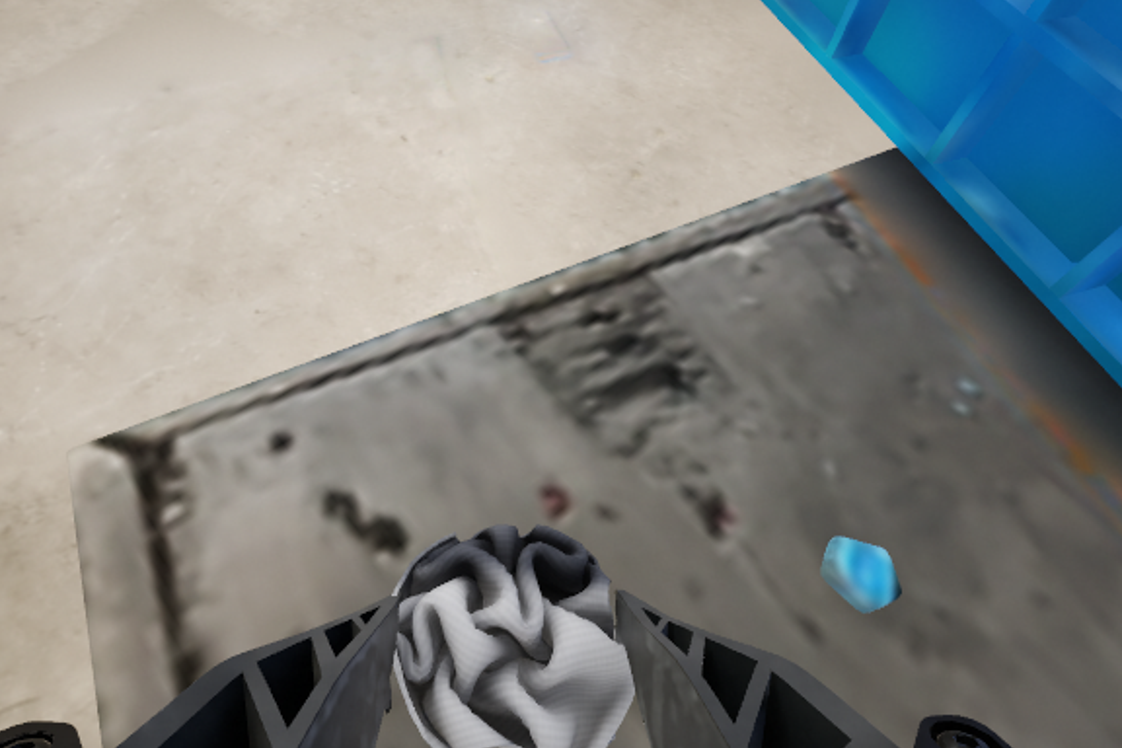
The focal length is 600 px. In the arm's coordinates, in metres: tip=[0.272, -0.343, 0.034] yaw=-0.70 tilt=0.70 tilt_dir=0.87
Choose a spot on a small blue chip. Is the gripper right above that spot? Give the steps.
Small blue chip: pixel (858, 581)
Going straight down, the gripper lands at: (510, 642)
Error right in the picture: about 0.080 m
Error up in the picture: about 0.012 m
Picture right, in the arm's axes = (cos(yaw), sin(yaw)) = (cos(-0.70), sin(-0.70)) = (0.765, -0.644)
Picture up, in the arm's axes = (-sin(yaw), cos(yaw)) = (0.644, 0.765)
Move = error right * picture right + error up * picture up = 0.080 * (0.765, -0.644) + 0.012 * (0.644, 0.765) = (0.069, -0.042) m
Target = tip + move = (0.272, -0.343) + (0.069, -0.042) = (0.341, -0.385) m
Distance to move = sqrt(0.069^2 + (-0.042)^2) = 0.081 m
Lined up (within 0.02 m)? 0.081 >= 0.02, so no
